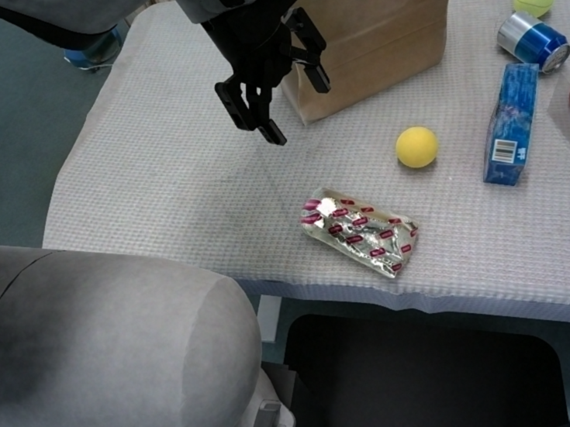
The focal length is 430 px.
Estimate depth: the yellow ball at (x=423, y=148). About 64.9 cm.
distance from camera to the silver snack packet at (x=386, y=248)? About 59.0 cm.
Is the blue box at (x=513, y=127) located more distant from the camera compared to point (x=319, y=98)? No.
From the camera, how far is point (x=431, y=262)? About 61.0 cm.
